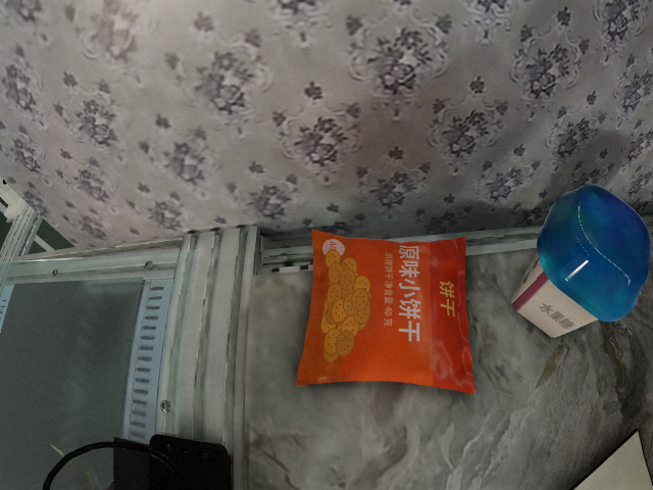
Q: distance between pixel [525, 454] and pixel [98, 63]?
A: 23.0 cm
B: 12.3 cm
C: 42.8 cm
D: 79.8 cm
C
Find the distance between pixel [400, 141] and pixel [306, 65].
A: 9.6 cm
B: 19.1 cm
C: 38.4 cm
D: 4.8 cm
A
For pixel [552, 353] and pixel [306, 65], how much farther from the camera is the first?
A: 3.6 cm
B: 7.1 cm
A
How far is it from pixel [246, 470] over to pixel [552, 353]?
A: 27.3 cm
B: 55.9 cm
A
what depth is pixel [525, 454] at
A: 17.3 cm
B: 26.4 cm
A
